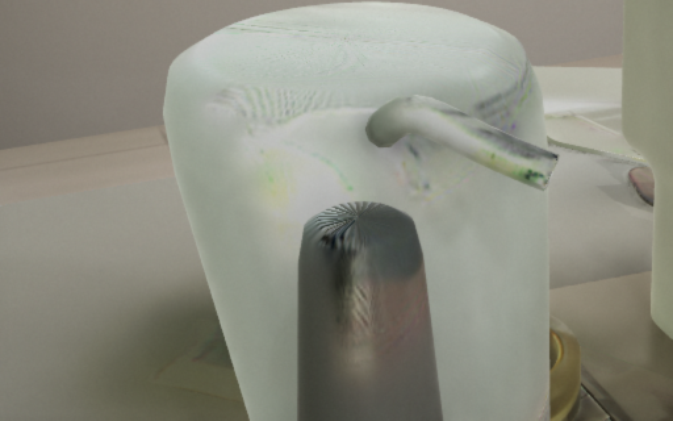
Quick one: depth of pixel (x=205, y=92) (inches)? 17.0 in.
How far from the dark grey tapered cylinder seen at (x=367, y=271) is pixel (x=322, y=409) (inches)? 1.6 in.
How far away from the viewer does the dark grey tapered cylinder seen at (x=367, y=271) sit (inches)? 13.9 in.
